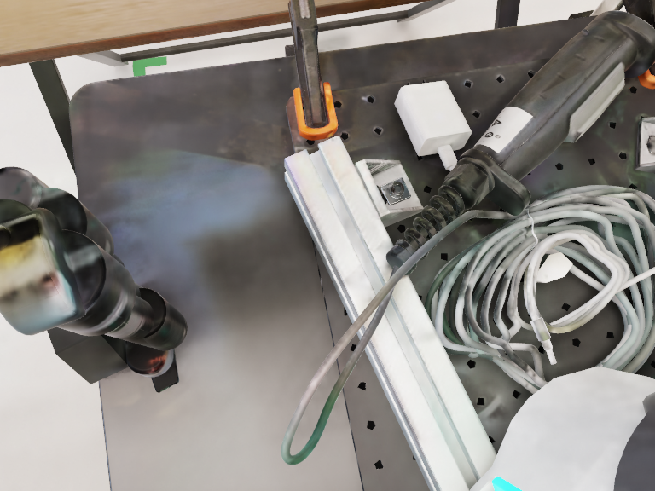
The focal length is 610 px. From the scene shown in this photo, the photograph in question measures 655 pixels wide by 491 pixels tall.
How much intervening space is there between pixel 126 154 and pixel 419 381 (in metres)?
0.26

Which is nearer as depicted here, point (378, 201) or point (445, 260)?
point (378, 201)

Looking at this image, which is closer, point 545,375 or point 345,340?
point 345,340

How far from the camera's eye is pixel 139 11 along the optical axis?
0.48 m

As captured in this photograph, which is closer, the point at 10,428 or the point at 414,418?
the point at 414,418

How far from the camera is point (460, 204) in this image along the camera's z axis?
1.256 feet

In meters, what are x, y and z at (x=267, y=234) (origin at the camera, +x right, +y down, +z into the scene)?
(-0.043, -0.008, 0.437)

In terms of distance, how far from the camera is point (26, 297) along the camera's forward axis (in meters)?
0.17

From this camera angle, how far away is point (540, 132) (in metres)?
0.40

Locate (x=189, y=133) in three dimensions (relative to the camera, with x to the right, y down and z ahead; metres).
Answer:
(-0.102, -0.083, 0.452)

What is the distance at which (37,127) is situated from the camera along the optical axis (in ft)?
3.93

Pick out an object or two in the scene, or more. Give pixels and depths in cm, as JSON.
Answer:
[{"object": "white charger", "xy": [437, 114], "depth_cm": 42.2}]

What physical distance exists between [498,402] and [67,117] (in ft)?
2.38

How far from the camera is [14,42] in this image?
0.47 m

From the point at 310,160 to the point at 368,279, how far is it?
3.37 inches

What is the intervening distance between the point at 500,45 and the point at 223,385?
336 millimetres

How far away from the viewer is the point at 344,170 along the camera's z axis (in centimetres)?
39.7

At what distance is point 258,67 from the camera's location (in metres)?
0.47
